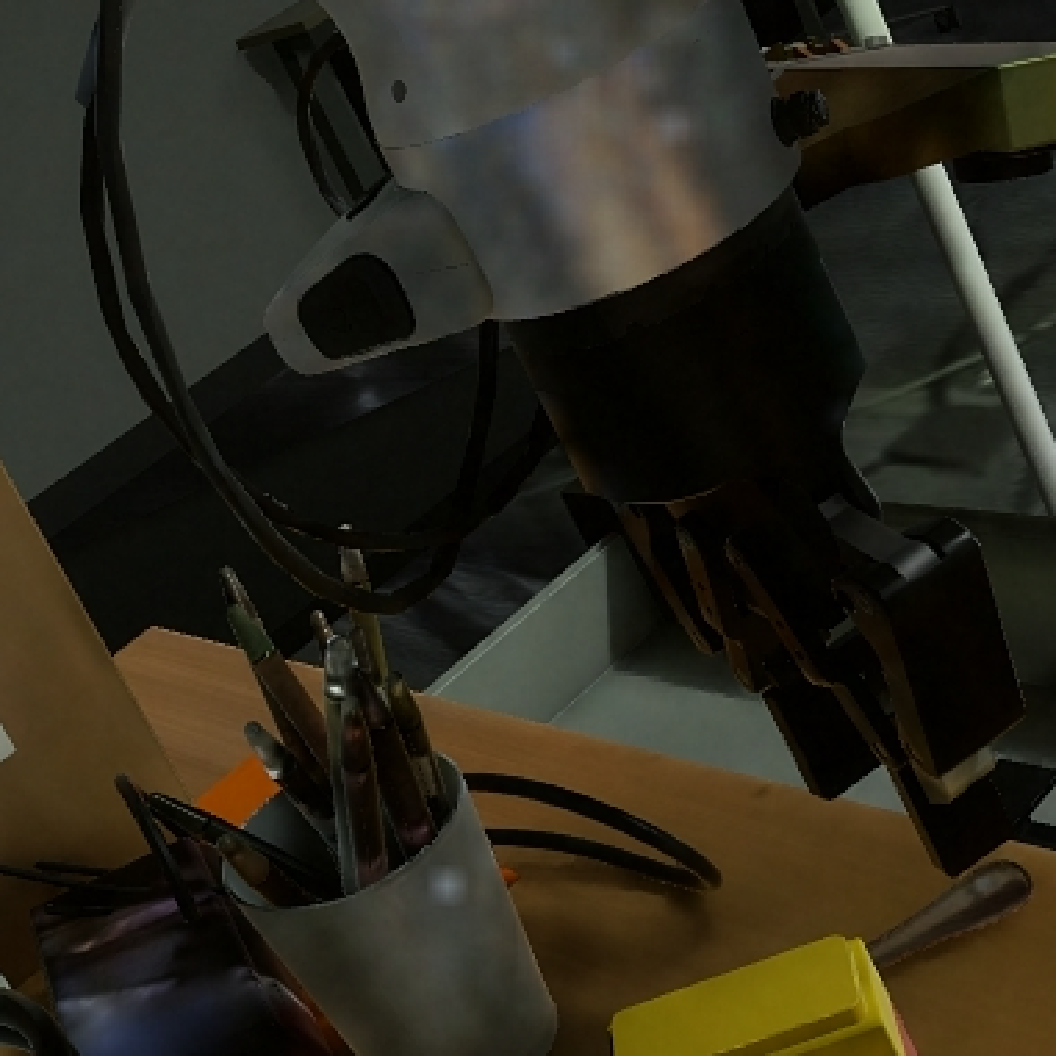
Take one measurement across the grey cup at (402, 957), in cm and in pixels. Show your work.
Physical size ≈ 6.3 cm
Endpoints: (316, 1003), (512, 901)
Size in the image = √((512 − 316)² + (1003 − 901)²) = 221 px
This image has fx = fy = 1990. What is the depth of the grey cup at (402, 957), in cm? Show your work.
Depth = focal length × physical size ÷ size in the image = 1990 × 6.3 ÷ 221 = 56.7 cm
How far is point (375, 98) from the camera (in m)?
0.443
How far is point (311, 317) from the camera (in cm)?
47.3
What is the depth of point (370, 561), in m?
1.527
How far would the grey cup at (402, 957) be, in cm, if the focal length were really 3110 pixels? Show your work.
Depth = focal length × physical size ÷ size in the image = 3110 × 6.3 ÷ 221 = 88.7 cm
